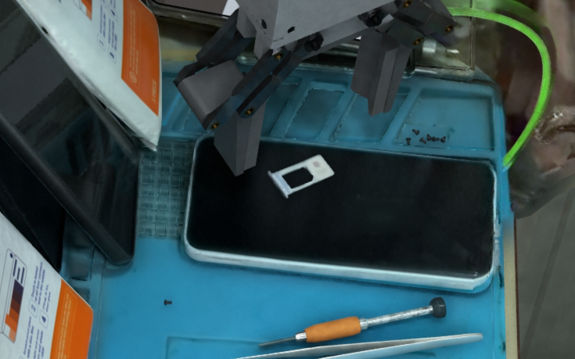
Q1. Estimate how far the spot at pixel (134, 352) lies from the orange handled screwdriver @ (353, 328) in the physical scene.
A1. The orange handled screwdriver @ (353, 328) and the spot at pixel (134, 352) are 0.11 metres apart.

Q2. What distance separates the spot at pixel (411, 166) from the black phone @ (365, 227)?
A2. The real-world distance between the spot at pixel (411, 166) and the black phone @ (365, 227) is approximately 0.05 metres.

Q3. What's the range from the camera to the spot at pixel (552, 281)?
A3. The camera sees the spot at pixel (552, 281) at a depth of 2.13 metres.

Q4. Distance of the black phone @ (365, 227) from the lens?
A4. The black phone @ (365, 227) sits 1.24 metres from the camera.

Q5. i need the depth for the silver tweezers @ (361, 350)
A5. The silver tweezers @ (361, 350) is at a depth of 1.21 metres.

Q6. Please verify whether the lens is less than 0.9 metres from the orange handled screwdriver @ (353, 328). (yes/no)
A6. no

Q7. Report the point-to-point distance between the spot at pixel (73, 90) and the spot at pixel (156, 240).
A7. The estimated distance from the spot at pixel (156, 240) to the spot at pixel (73, 90) is 0.09 metres.

